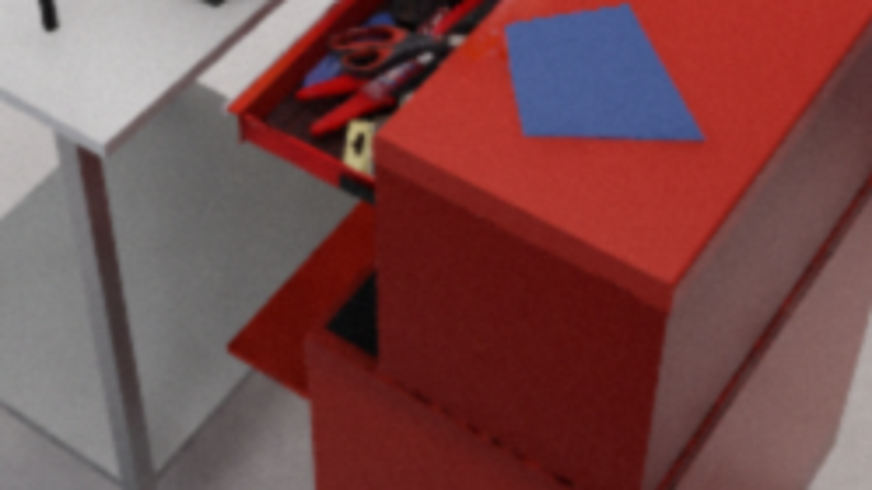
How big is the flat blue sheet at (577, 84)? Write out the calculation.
True span ~ 12.3 cm
Edges: (515, 94), (665, 71)
Span in pixels = sqrt((665 - 515)**2 + (94 - 71)**2) = 152 px
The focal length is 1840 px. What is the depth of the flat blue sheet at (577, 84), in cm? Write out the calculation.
Depth = focal length * true span / span in pixels = 1840 * 12.3 / 152 = 148.9 cm
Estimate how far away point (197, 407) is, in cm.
226.5
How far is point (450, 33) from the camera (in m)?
1.742
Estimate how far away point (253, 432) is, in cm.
249.5
